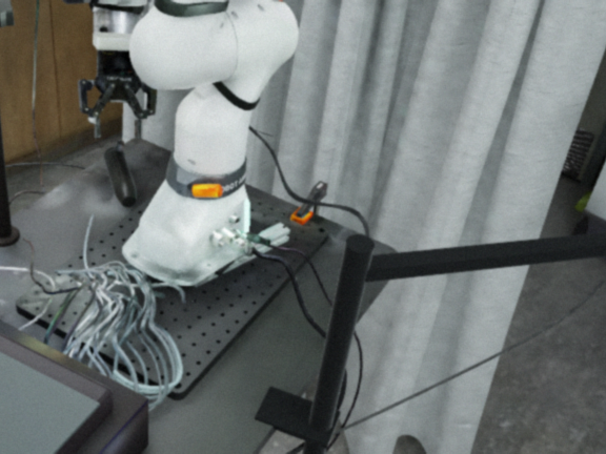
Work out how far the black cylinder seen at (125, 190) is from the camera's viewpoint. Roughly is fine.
1.4 metres
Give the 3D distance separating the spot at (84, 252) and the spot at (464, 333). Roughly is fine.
0.9 metres
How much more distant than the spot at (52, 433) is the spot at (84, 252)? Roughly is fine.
0.4 metres
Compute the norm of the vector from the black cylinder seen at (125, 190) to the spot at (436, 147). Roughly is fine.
0.7 metres
